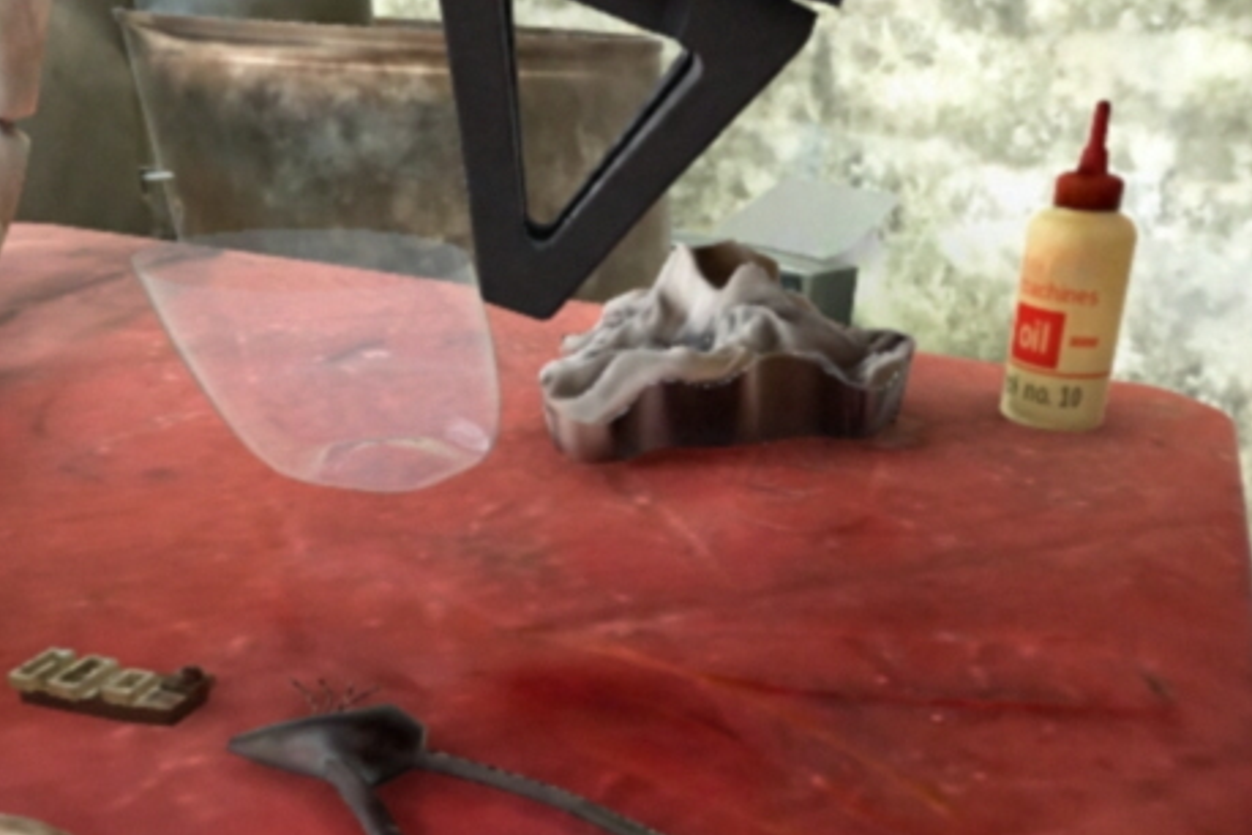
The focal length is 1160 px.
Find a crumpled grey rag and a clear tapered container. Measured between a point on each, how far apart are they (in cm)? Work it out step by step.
Crumpled grey rag: pixel (707, 334), depth ≈ 43.8 cm
Clear tapered container: pixel (320, 337), depth ≈ 30.4 cm
Gap across the image ≈ 9.9 cm
Depth gap = 43.8 - 30.4 = 13.4 cm
Total distance = sqrt(gap across the image^2 + depth gap^2) = sqrt(9.9^2 + 13.4^2) = 16.7 cm
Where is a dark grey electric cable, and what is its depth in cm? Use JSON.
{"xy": [369, 740], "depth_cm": 21.9}
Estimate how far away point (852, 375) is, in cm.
41.4
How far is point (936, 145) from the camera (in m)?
1.902
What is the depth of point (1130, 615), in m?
0.303
